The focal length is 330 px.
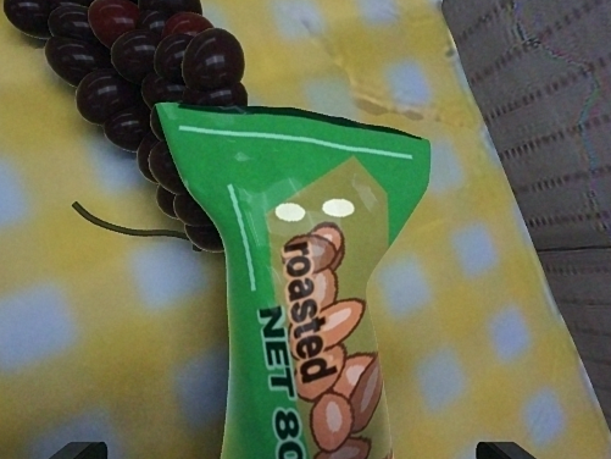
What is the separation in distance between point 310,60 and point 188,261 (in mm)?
127

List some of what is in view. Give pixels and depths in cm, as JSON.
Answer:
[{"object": "snack bag", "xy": [292, 424], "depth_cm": 9.6}, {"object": "dark red grapes", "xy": [148, 44], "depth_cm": 11.5}]

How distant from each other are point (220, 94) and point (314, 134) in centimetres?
3.5

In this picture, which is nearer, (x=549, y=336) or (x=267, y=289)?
(x=267, y=289)

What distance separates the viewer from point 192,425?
0.141 m

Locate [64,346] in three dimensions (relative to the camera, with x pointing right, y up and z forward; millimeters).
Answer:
(-96, -46, 128)

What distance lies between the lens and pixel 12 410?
120 mm

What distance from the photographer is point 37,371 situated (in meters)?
0.124

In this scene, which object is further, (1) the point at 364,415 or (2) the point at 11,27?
(2) the point at 11,27

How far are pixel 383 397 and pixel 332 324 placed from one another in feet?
0.123

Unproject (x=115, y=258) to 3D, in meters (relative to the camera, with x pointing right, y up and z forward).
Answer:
(-0.081, -0.012, 0.138)

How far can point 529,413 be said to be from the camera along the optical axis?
0.206 m

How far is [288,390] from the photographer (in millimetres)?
97

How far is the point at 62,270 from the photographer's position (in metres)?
0.130

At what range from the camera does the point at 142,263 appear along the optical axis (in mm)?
141

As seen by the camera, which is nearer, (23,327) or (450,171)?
(23,327)

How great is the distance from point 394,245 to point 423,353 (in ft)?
0.197

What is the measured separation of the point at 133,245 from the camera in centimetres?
14.1
